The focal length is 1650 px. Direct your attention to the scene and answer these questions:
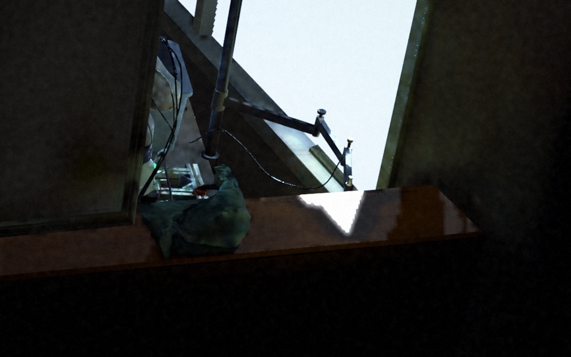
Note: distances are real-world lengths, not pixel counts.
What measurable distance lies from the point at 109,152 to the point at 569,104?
112.6 centimetres

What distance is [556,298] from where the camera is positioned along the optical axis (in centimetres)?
415.8

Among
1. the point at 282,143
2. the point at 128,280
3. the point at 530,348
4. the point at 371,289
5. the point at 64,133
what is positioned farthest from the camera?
the point at 282,143

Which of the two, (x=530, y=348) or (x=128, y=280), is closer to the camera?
(x=128, y=280)

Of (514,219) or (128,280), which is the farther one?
(514,219)

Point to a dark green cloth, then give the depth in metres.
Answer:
[169, 225], 3.759 metres

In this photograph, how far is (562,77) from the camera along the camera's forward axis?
3.90 m

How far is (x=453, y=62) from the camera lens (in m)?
4.32

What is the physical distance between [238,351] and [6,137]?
884 millimetres

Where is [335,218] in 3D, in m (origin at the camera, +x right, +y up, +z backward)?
(0.122, -0.097, -4.008)

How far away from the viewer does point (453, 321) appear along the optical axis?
4184mm

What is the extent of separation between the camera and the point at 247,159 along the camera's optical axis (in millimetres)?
5471

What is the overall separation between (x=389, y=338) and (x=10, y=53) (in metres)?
1.34

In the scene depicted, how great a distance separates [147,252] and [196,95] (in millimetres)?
2153

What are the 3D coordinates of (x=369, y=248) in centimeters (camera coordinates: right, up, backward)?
(20.0, -16.7, -394.0)

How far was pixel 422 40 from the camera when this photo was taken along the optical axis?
173.71 inches

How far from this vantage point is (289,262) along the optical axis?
385.3 cm

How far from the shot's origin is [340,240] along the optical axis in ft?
12.83
